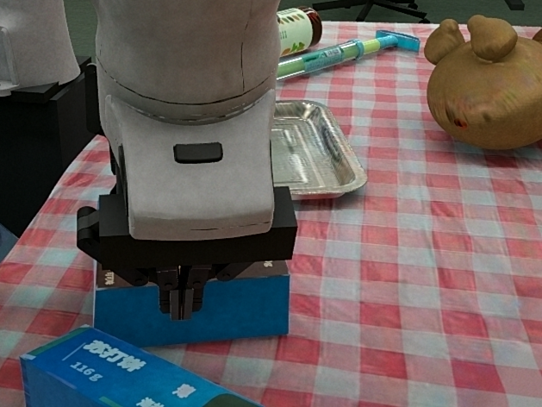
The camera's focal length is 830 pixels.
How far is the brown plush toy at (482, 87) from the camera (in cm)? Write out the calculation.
True size ≈ 13.7 cm
Edge pixels: (482, 15), (482, 148)
Size in pixels = 148 - 15 = 133 px
Distance from the camera = focal length * true size / size in pixels = 830 * 13.7 / 133 = 85.5 cm
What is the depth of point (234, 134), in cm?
37.2
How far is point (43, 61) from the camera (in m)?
1.101
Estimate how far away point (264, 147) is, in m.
0.371
